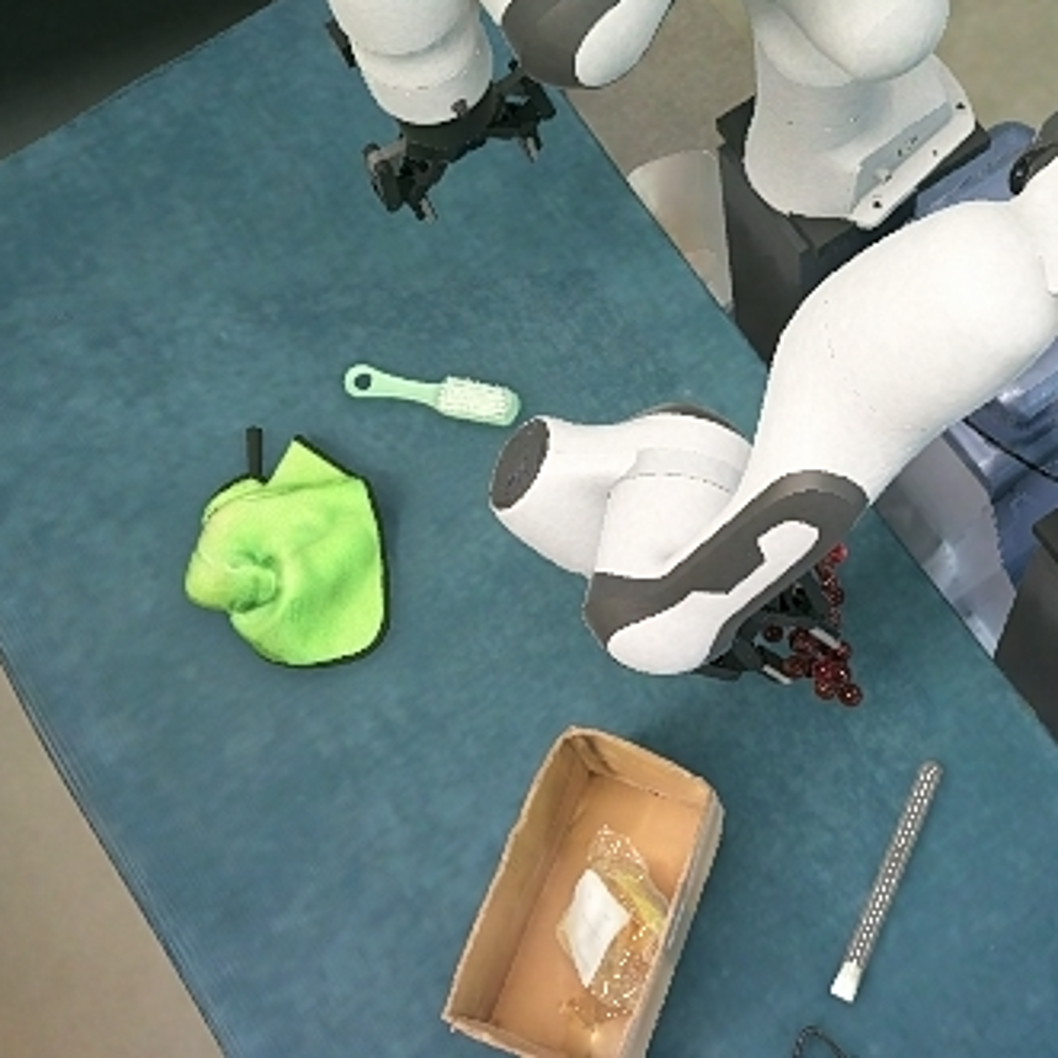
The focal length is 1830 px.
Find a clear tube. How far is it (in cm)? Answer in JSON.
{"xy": [909, 839], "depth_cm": 151.6}
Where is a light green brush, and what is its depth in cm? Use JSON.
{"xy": [490, 401], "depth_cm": 166.3}
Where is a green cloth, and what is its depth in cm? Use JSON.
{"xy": [327, 570], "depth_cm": 158.4}
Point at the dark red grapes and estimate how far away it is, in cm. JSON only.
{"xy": [829, 666], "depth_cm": 146.9}
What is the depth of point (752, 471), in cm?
107.1
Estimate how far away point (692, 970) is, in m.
1.50
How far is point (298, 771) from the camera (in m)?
1.57
